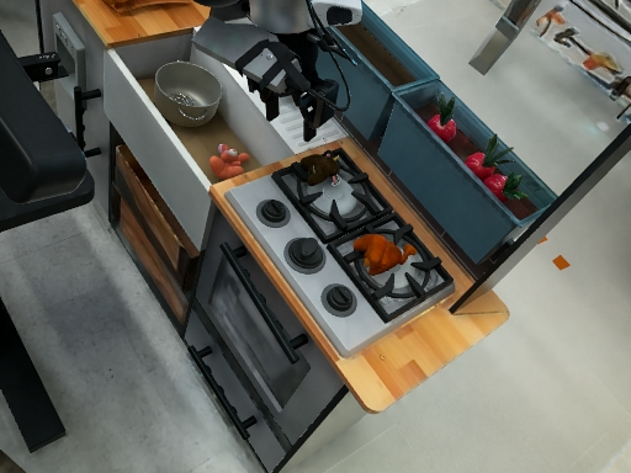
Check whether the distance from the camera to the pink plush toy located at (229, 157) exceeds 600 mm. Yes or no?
Yes
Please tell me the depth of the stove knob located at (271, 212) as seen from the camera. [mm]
About 833 mm
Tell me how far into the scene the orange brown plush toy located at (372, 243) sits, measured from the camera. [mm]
About 798 mm
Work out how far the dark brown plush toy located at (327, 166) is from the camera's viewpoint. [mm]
About 868 mm
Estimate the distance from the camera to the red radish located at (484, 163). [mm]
About 779 mm
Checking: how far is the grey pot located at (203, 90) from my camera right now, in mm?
About 1100 mm
